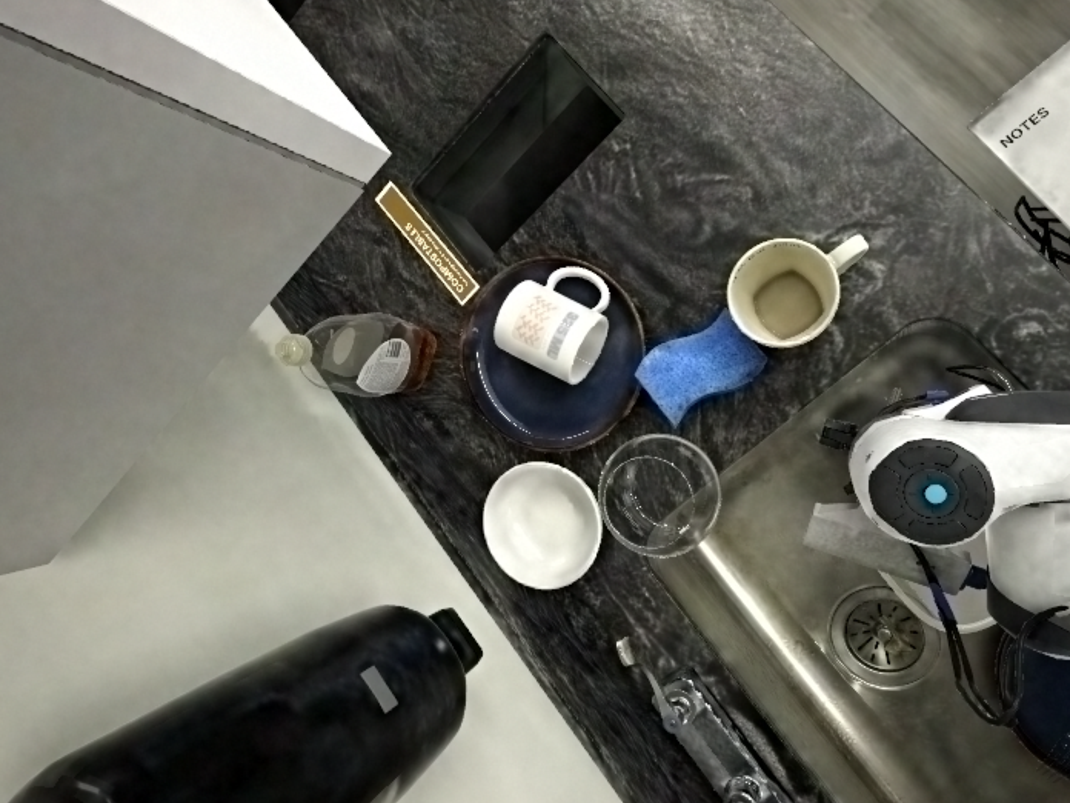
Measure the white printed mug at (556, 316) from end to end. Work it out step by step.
Physical size ≈ 11.8 cm
Edges: (533, 364), (581, 267)
Size in the image = √((581 − 533)² + (364 − 267)²) = 108 px
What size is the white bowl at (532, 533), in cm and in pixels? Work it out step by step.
Physical size ≈ 13.9 cm
Edges: (542, 461), (542, 588)
Size in the image = 588 − 461 = 127 px
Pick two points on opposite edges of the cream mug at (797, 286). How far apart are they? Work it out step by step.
Physical size ≈ 8.9 cm
Edges: (796, 240), (800, 344)
Size in the image = √((800 − 796)² + (344 − 240)²) = 104 px
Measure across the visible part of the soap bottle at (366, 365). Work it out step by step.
Physical size ≈ 9.4 cm
Edges: (362, 396), (374, 312)
Size in the image = √((374 − 362)² + (396 − 312)²) = 85 px
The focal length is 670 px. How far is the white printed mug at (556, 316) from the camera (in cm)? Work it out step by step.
Distance from the camera = focal length × physical size / size in the image = 670 × 11.8 / 108 = 73.2 cm
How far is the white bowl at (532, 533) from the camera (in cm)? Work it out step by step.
Distance from the camera = focal length × physical size / size in the image = 670 × 13.9 / 127 = 73.3 cm
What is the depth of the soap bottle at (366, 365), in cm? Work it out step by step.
Distance from the camera = focal length × physical size / size in the image = 670 × 9.4 / 85 = 74.1 cm
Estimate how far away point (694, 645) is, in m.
0.72
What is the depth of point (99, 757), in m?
0.27
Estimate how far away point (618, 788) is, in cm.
65.2
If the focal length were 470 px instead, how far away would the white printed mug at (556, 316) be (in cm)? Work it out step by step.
Distance from the camera = focal length × physical size / size in the image = 470 × 11.8 / 108 = 51.4 cm
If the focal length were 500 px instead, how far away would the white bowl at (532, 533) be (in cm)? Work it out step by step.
Distance from the camera = focal length × physical size / size in the image = 500 × 13.9 / 127 = 54.7 cm
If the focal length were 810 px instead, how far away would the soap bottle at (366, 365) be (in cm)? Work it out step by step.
Distance from the camera = focal length × physical size / size in the image = 810 × 9.4 / 85 = 89.6 cm
